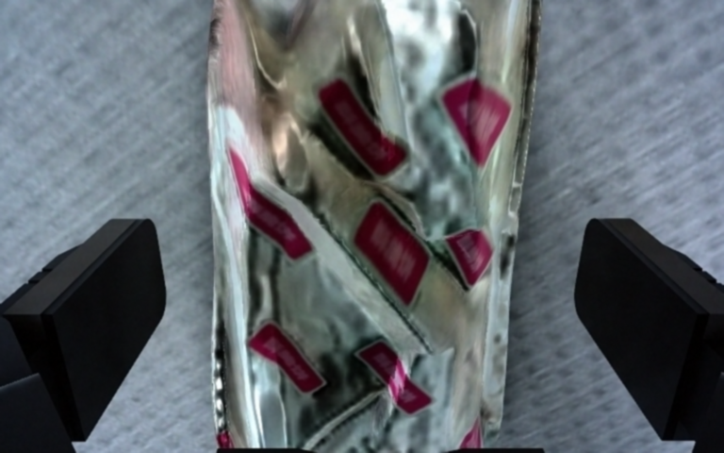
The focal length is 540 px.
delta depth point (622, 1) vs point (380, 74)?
Approximately 3.9 centimetres.

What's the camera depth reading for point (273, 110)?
I'd estimate 11.1 centimetres.

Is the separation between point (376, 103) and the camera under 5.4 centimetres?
no

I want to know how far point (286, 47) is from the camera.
11.1 centimetres from the camera.

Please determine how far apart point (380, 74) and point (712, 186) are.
I'd say 11.9 centimetres.

